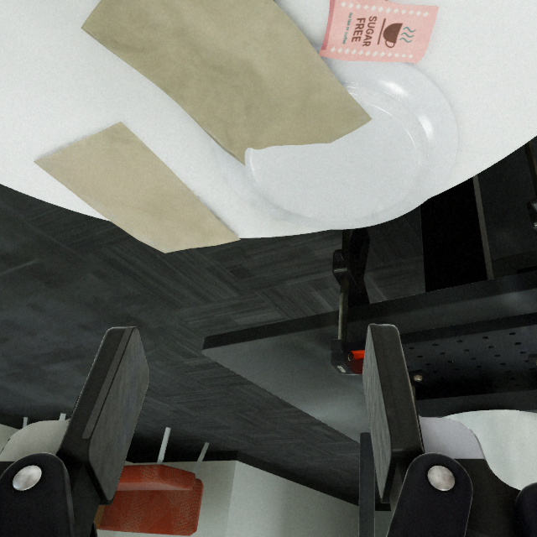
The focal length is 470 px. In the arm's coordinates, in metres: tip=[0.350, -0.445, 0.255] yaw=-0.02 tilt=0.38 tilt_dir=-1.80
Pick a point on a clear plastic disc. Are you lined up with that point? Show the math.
Clear plastic disc: pixel (416, 160)
Where the gripper would land: above the picture
Offset right in the picture: about 0.085 m
Offset up in the picture: about -0.131 m
Picture right, in the arm's axes = (cos(yaw), sin(yaw)) = (cos(-0.02), sin(-0.02)) = (1.000, -0.020)
Picture up, in the arm's axes = (-sin(yaw), cos(yaw)) = (0.020, 1.000)
Move = offset right * picture right + offset up * picture up = 0.085 * (1.000, -0.020) + (-0.131) * (0.020, 1.000) = (0.082, -0.133) m
Goal = tip + move = (0.350, -0.445) + (0.082, -0.133) = (0.432, -0.578) m
Distance to move = sqrt(0.082^2 + (-0.133)^2) = 0.156 m
Lined up (within 0.02 m)? 0.156 >= 0.02, so no
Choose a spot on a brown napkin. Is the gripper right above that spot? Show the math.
Brown napkin: pixel (291, 87)
Where the gripper would land: above the picture
Offset right in the picture: about -0.008 m
Offset up in the picture: about -0.075 m
Picture right, in the arm's axes = (cos(yaw), sin(yaw)) = (cos(-0.02), sin(-0.02)) = (1.000, -0.020)
Picture up, in the arm's axes = (-sin(yaw), cos(yaw)) = (0.020, 1.000)
Move = offset right * picture right + offset up * picture up = -0.008 * (1.000, -0.020) + (-0.075) * (0.020, 1.000) = (-0.009, -0.075) m
Goal = tip + move = (0.350, -0.445) + (-0.009, -0.075) = (0.341, -0.520) m
Distance to move = sqrt((-0.009)^2 + (-0.075)^2) = 0.076 m
Lined up (within 0.02 m)? 0.076 >= 0.02, so no
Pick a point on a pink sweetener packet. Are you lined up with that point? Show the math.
Pink sweetener packet: pixel (391, 37)
Where the gripper would land: above the picture
Offset right in the picture: about 0.051 m
Offset up in the picture: about -0.042 m
Picture right, in the arm's axes = (cos(yaw), sin(yaw)) = (cos(-0.02), sin(-0.02)) = (1.000, -0.020)
Picture up, in the arm's axes = (-sin(yaw), cos(yaw)) = (0.020, 1.000)
Move = offset right * picture right + offset up * picture up = 0.051 * (1.000, -0.020) + (-0.042) * (0.020, 1.000) = (0.050, -0.043) m
Goal = tip + move = (0.350, -0.445) + (0.050, -0.043) = (0.400, -0.488) m
Distance to move = sqrt(0.050^2 + (-0.043)^2) = 0.066 m
Lined up (within 0.02 m)? 0.066 >= 0.02, so no
